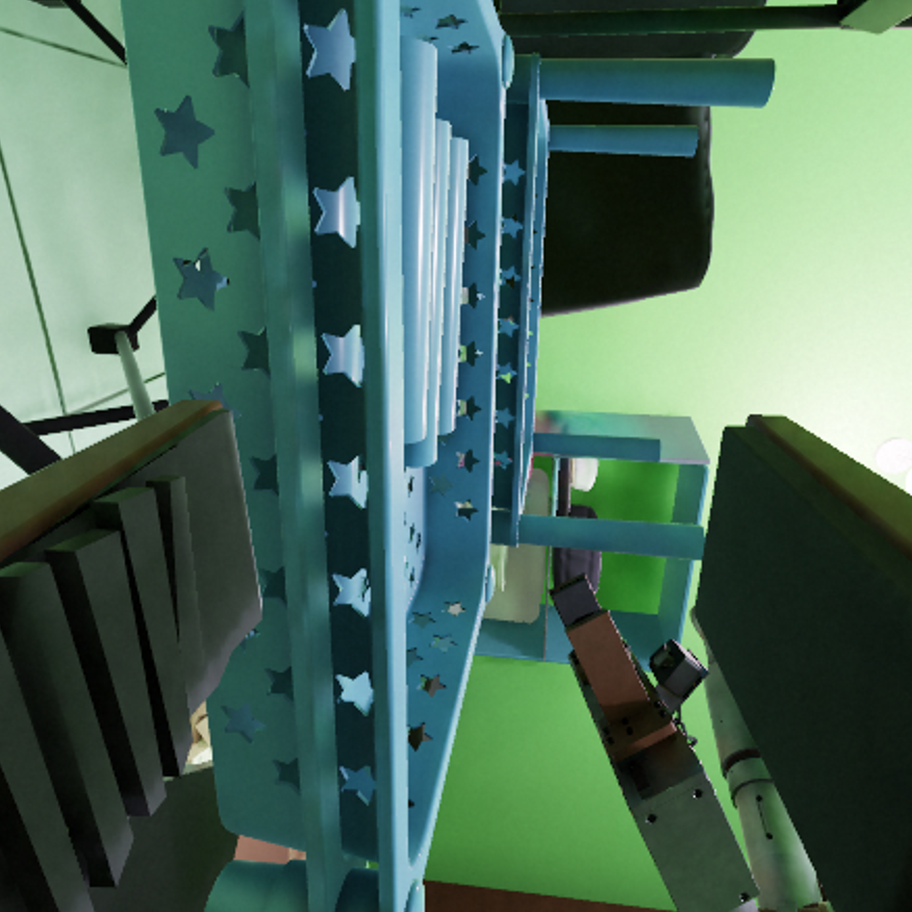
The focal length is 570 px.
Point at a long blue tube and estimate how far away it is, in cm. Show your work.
Location: (688, 142)
Endpoints: (548, 140), (697, 140)
Apparent span = 697 - 548 = 149 px
Physical span: about 11.4 cm
Distance = focal length * physical span / apparent span = 570 * 11.4 / 149 = 43.6 cm
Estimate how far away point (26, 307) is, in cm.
61.0
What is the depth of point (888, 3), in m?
0.323
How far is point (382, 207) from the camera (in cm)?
9.8
